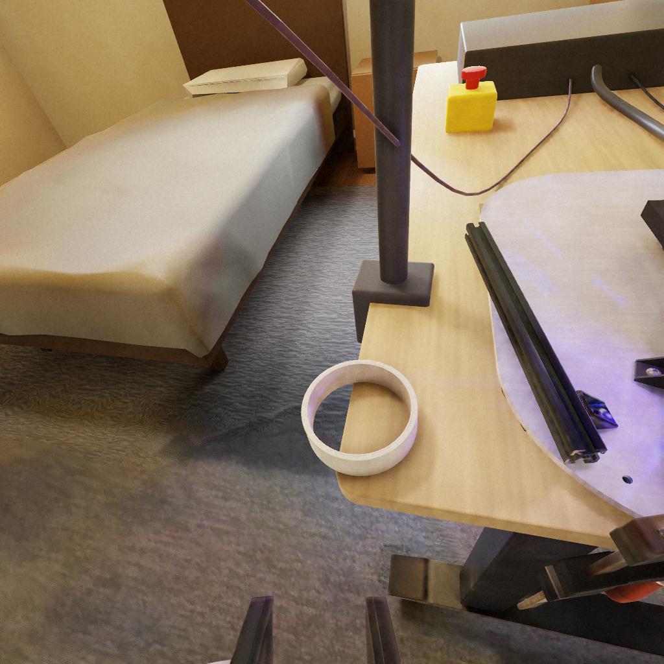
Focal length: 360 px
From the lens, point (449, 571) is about 30.2 inches away.
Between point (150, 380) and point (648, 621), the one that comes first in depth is point (648, 621).
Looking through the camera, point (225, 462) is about 43.2 inches away.
